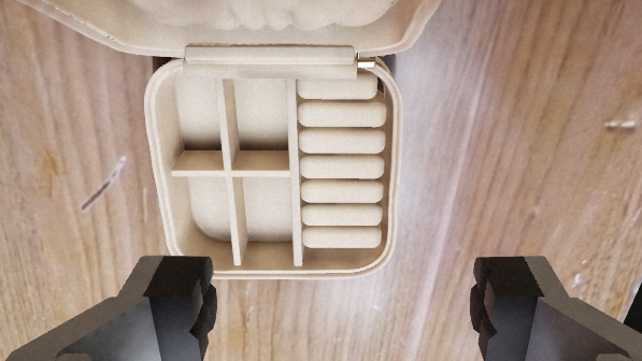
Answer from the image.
In this wrist-cam shot, is pixel column 88, row 118 on the left or the right side of the fingers? -> Left
how far is pixel column 88, row 118 in front of gripper along the direction its pointing
(Unit: cm) -> 13.0 centimetres
Along the approach direction, how far is pixel column 47, row 140 past the fingertips? (Unit: cm) -> 13.0 centimetres
Does pixel column 47, row 140 appear on the left or right relative to the tool tip? -> Left
